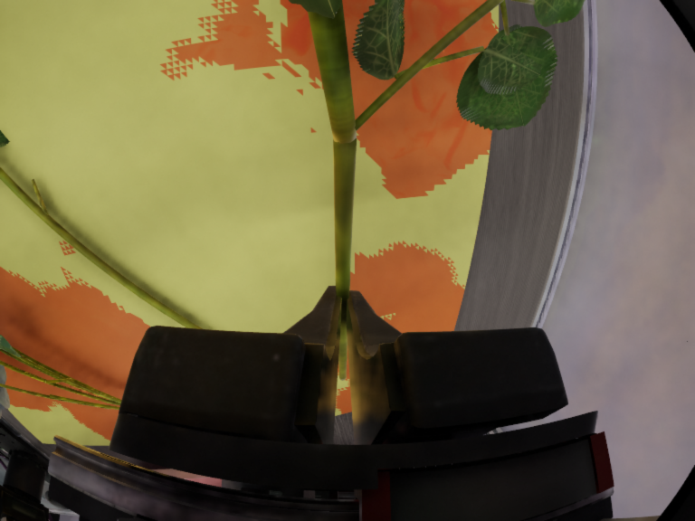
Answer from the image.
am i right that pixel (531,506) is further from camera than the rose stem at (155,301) No
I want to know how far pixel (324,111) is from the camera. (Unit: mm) About 167 millimetres
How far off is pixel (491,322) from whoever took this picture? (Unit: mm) About 327 millimetres
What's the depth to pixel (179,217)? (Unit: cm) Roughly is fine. About 17 centimetres
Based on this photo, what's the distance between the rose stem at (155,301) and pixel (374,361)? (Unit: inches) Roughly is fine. About 8 inches
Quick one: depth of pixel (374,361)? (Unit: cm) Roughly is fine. About 4 centimetres
